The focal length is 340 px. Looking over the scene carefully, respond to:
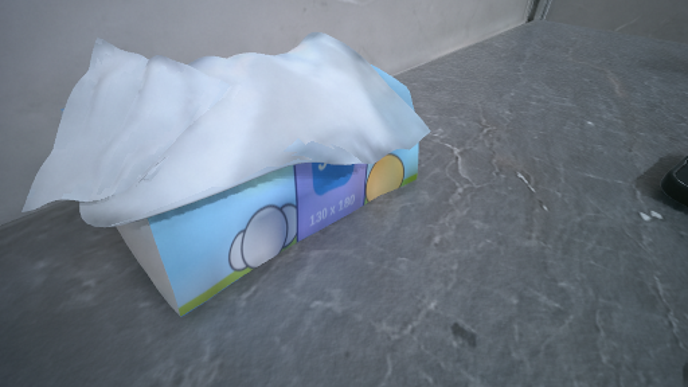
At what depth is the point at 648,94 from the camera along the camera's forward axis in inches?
12.06

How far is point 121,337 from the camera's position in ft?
0.369

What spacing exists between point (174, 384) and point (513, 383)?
105 millimetres

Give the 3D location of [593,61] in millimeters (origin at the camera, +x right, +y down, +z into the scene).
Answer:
(284, -151, 382)

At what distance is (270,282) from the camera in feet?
0.433

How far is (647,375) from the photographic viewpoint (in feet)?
0.359

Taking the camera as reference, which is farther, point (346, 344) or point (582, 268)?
point (582, 268)

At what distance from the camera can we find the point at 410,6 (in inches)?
13.45

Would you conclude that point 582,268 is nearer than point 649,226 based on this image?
Yes

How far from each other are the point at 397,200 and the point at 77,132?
132 millimetres

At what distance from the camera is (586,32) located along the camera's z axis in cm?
49.0

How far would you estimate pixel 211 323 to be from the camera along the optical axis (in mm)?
118

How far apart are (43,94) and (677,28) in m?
0.751

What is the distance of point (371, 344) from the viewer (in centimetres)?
11.4

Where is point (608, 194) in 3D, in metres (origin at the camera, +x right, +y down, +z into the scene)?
(0.146, 0.000, 0.186)

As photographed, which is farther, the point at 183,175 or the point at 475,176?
the point at 475,176

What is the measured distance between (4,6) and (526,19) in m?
0.680

